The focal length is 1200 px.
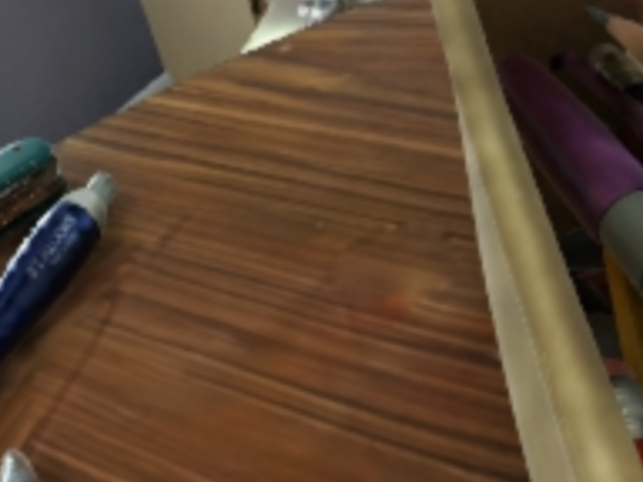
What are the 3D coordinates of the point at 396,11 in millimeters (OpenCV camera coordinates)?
(23, -72, 396)

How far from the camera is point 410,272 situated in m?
0.288

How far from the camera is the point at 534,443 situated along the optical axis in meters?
0.187

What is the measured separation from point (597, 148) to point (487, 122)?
0.214 ft

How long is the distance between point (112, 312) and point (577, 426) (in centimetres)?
22.3

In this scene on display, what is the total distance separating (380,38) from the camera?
0.385 m

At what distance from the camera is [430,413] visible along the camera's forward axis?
249mm

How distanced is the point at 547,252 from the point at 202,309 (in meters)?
0.192

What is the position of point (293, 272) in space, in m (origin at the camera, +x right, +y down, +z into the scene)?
(-0.007, 0.008, 0.299)

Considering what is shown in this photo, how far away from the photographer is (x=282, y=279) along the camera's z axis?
0.978ft

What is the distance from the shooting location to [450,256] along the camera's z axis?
0.289 metres

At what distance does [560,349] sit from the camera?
101mm

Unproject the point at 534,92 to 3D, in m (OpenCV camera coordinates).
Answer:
(0.035, -0.025, 0.209)

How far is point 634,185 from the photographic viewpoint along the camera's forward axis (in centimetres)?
18.4

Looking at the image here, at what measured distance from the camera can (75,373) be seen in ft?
0.948
